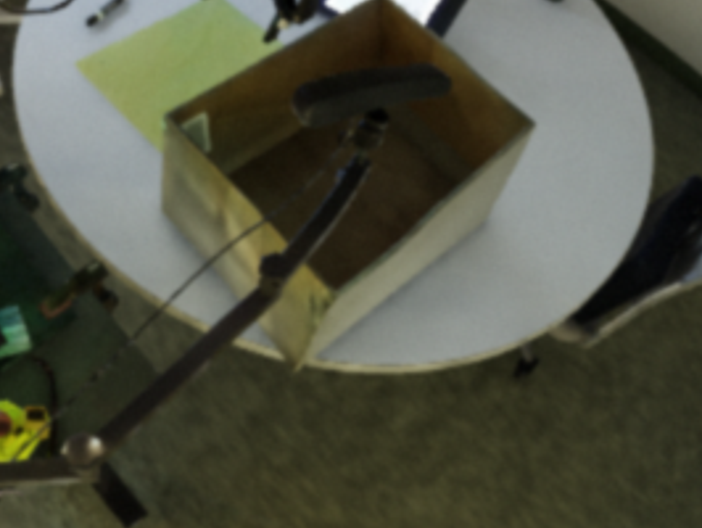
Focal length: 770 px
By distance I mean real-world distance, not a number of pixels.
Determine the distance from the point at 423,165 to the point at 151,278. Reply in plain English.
0.53 m
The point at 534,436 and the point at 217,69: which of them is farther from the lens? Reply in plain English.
The point at 534,436 is deeper.
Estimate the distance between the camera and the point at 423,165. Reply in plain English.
The point at 423,165 sits about 1.39 m away.
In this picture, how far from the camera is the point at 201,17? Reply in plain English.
Close to 1.48 m.
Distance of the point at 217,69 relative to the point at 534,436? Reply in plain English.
Estimated: 1.24 m.
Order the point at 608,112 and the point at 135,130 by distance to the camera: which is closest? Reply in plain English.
That's the point at 135,130.
